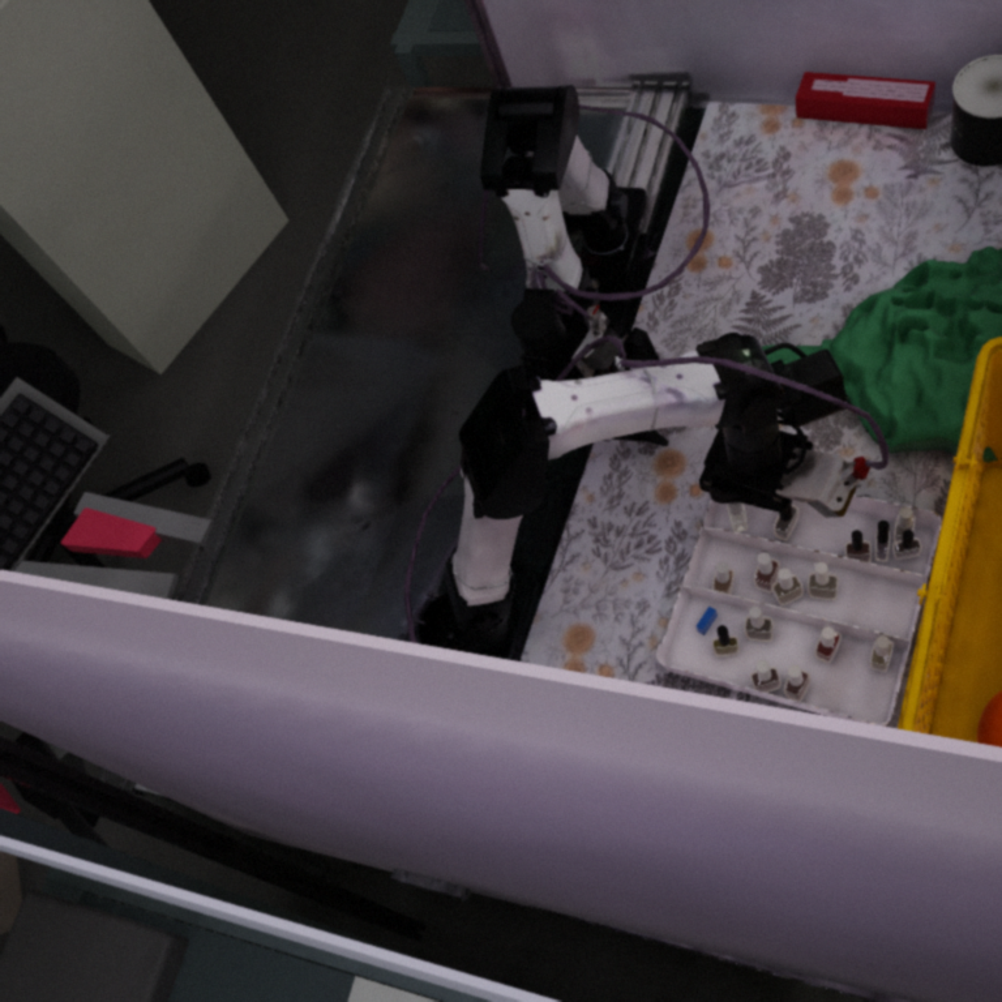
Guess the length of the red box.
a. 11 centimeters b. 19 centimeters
b.
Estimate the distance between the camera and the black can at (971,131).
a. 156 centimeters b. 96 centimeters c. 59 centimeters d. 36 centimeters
a.
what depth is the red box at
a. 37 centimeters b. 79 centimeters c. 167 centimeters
c.
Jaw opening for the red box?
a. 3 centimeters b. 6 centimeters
b.
